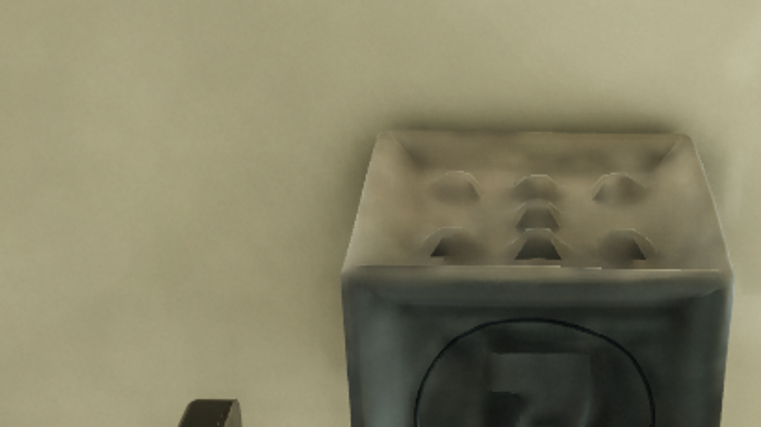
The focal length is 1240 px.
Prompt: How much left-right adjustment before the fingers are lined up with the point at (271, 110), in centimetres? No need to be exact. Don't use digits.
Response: Left four centimetres.

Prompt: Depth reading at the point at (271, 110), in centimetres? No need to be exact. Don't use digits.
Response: Twenty-two centimetres.

